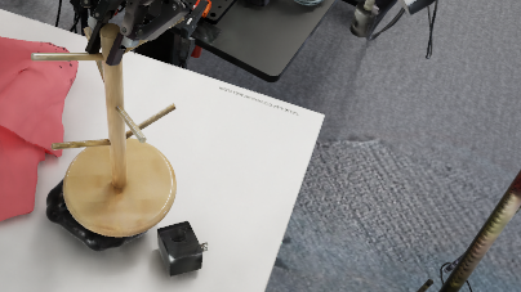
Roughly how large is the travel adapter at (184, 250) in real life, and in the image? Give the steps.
True size ~ 7.5 cm
Endpoints: (176, 222), (190, 271)
Size in the image = sqrt((190 - 176)**2 + (271 - 222)**2) = 51 px
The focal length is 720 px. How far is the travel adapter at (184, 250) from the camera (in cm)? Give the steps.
Depth = focal length * true size / size in the image = 720 * 7.5 / 51 = 105.9 cm
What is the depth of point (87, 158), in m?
1.08
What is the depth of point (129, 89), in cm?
128.0
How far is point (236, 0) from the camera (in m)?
1.41
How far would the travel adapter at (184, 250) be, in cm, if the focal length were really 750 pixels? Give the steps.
Depth = focal length * true size / size in the image = 750 * 7.5 / 51 = 110.3 cm
